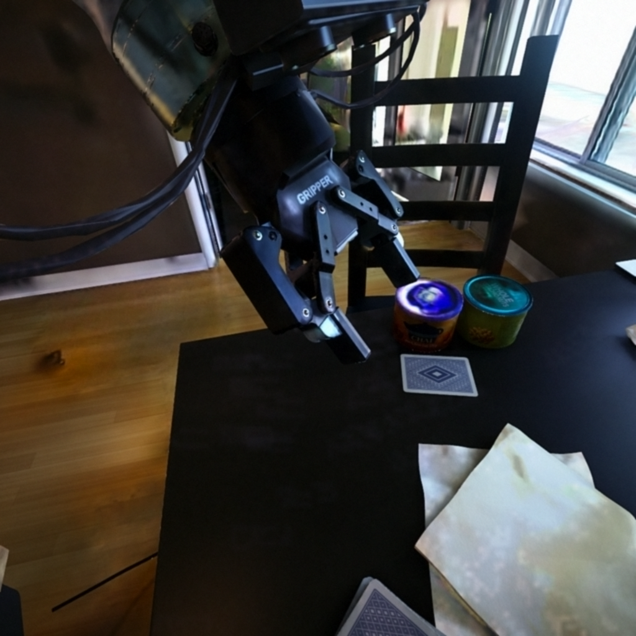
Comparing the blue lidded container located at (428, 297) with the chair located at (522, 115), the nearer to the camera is the blue lidded container.
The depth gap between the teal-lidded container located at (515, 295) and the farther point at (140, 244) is 1.45 meters.
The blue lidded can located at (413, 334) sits 0.48 meters from the camera.
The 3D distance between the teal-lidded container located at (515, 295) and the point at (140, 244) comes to 1.92 meters.
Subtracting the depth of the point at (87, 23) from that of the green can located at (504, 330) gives -0.88 meters.
